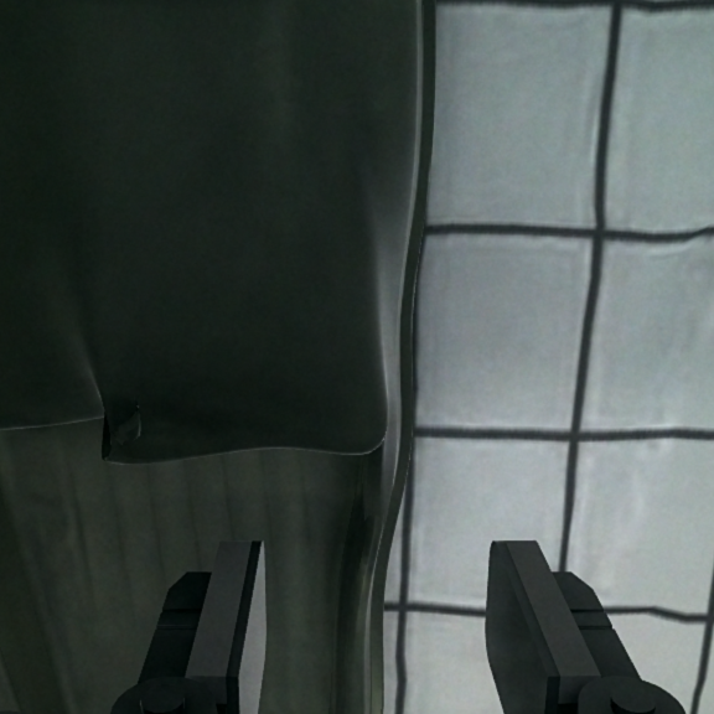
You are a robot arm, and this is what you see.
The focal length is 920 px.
Along the approach direction, how far is point (x=286, y=460) past the fingertips in cm? Format: JSON
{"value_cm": 6.0}
Please say distance from gripper finger tip until point (x=171, y=280). (Unit: cm) Format: JSON
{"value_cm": 6.1}
What's the lateral misalignment of point (x=286, y=460) relative to the jaws in cm? Format: JSON Positive means right.
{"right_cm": -1.7}
fingertips—point (x=63, y=533) distance in cm? Format: JSON
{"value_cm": 9.2}
